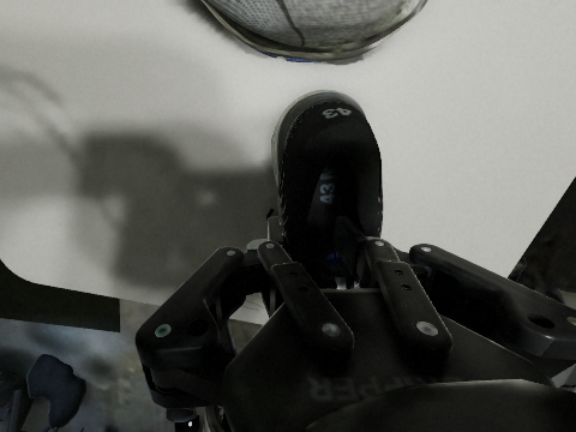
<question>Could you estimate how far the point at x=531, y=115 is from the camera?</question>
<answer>That's 25.8 cm.</answer>
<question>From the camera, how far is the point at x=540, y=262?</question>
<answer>138.8 cm or so.</answer>
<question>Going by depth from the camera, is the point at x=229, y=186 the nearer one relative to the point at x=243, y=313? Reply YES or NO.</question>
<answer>YES</answer>
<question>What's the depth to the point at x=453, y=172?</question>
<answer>The point at x=453, y=172 sits about 27.2 cm away.</answer>
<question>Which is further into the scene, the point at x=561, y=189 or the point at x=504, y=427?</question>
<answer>Farther: the point at x=561, y=189</answer>
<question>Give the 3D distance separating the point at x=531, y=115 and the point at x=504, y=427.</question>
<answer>It's about 31.3 cm.</answer>
